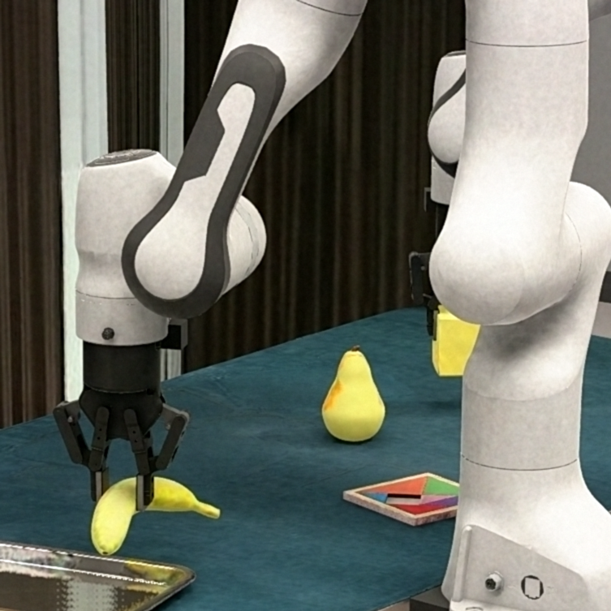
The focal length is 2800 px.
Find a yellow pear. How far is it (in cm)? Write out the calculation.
Pixel: (362, 406)
Opposite edges: (337, 370), (364, 439)
Apparent span = √((364 - 337)² + (439 - 370)²) = 74 px
Real span ≈ 8.4 cm
Distance from the camera = focal length × real span / apparent span = 2800 × 8.4 / 74 = 317.8 cm
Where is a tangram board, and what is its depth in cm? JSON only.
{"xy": [438, 515], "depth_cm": 292.6}
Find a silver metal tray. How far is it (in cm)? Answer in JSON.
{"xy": [56, 578], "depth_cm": 272.3}
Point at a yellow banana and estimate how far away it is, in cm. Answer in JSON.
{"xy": [114, 517], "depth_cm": 266.3}
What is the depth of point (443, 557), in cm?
281.0
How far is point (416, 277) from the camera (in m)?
3.29
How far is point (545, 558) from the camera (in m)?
2.54
